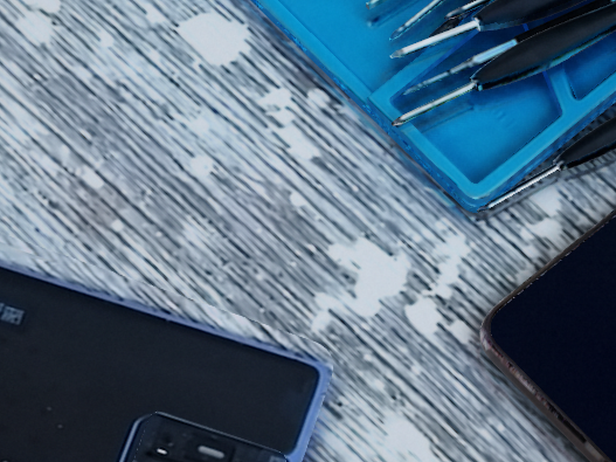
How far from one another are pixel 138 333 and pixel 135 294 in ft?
0.048

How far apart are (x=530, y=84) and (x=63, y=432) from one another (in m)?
0.195

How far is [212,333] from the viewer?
1065 millimetres

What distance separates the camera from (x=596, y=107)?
110.1 cm

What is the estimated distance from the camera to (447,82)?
1.106 meters

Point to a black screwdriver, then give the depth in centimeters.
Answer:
(573, 154), 109.4 centimeters

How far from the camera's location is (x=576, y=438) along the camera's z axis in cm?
104.8

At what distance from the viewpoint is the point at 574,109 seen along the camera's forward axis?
1.100 metres

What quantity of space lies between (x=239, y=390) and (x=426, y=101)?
119mm

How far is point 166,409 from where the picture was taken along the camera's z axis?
3.438ft

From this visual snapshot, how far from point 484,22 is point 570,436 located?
5.63 inches

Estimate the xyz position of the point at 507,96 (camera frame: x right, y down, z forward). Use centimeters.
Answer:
(6.5, -4.4, 110.5)

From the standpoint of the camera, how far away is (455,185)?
3.561 ft

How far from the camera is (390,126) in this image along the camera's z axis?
3.596 ft

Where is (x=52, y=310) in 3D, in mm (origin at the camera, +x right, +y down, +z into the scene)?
(-80, 25, 1064)
